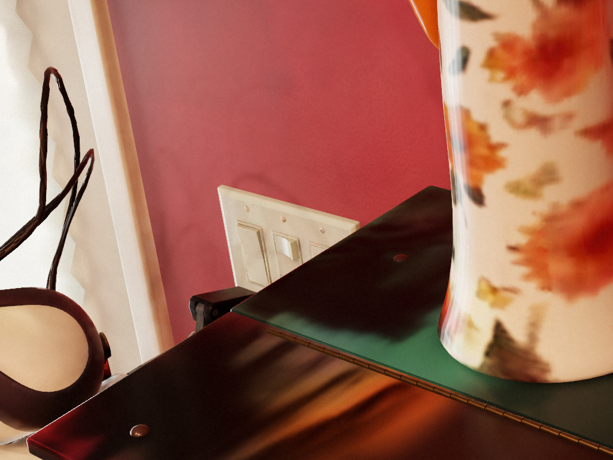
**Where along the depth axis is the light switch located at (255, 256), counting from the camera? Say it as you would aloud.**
One thousand three hundred sixty millimetres.

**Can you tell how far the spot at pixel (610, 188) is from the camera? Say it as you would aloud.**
Eight hundred forty-nine millimetres.

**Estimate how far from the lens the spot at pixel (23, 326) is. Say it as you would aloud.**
One thousand nine millimetres.

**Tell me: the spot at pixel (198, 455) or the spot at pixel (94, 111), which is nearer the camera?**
The spot at pixel (198, 455).

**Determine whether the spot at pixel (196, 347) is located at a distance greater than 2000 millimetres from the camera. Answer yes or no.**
No.

